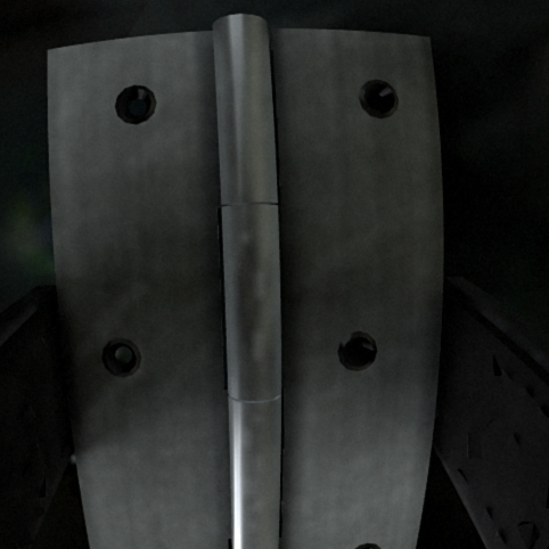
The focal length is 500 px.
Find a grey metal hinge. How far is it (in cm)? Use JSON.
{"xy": [173, 432], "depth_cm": 7.4}
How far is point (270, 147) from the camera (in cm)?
6.0
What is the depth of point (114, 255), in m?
0.07
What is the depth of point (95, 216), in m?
0.07
